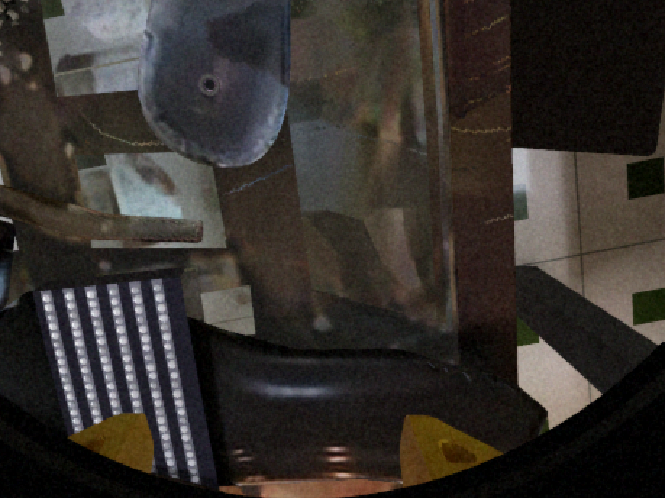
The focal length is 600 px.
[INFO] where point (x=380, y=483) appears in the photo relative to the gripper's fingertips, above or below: below
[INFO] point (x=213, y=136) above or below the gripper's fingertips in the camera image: above
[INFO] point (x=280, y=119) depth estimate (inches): 8.6
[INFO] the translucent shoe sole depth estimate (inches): 8.6
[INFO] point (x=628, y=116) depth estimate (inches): 16.8
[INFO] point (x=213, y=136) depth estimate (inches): 8.9
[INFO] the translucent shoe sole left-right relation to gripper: left
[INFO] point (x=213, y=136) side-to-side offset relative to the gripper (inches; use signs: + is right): -1.1
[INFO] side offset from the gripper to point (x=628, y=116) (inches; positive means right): 9.4
